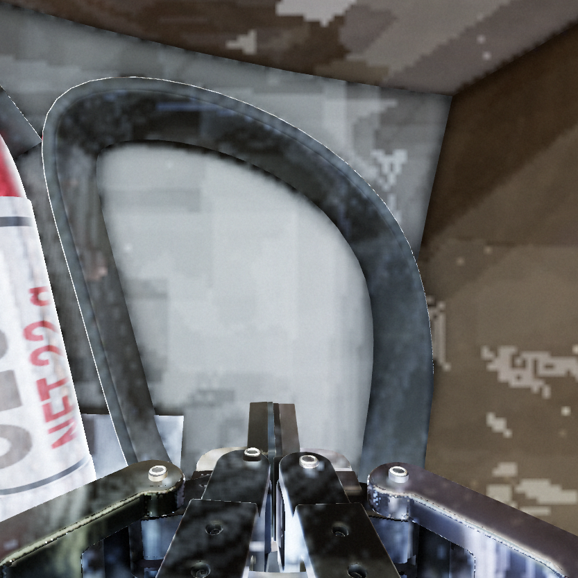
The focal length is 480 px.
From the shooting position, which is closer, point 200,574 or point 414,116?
point 200,574

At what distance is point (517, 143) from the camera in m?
0.173

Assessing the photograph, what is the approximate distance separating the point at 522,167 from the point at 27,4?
0.180 meters

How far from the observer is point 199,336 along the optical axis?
7.65 inches

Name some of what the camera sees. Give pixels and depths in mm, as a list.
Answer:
- glue stick (19,456): 145 mm

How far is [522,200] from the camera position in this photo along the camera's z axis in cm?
16.5

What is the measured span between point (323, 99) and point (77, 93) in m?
0.100

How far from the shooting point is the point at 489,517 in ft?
0.280

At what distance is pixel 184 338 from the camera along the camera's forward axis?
0.193 metres

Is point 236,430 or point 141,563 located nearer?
point 141,563

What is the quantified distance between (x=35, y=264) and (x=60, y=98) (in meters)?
0.052

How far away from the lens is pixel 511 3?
145mm

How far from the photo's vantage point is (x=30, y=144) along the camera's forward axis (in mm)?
172

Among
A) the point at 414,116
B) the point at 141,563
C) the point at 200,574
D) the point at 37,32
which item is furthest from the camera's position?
the point at 414,116

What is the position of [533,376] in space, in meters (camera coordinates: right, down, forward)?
(0.073, 0.026, 0.148)

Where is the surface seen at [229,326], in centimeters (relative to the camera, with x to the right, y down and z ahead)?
(-2.5, 1.6, 19.8)

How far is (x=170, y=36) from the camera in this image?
0.180 metres

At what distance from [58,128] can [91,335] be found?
0.066 meters
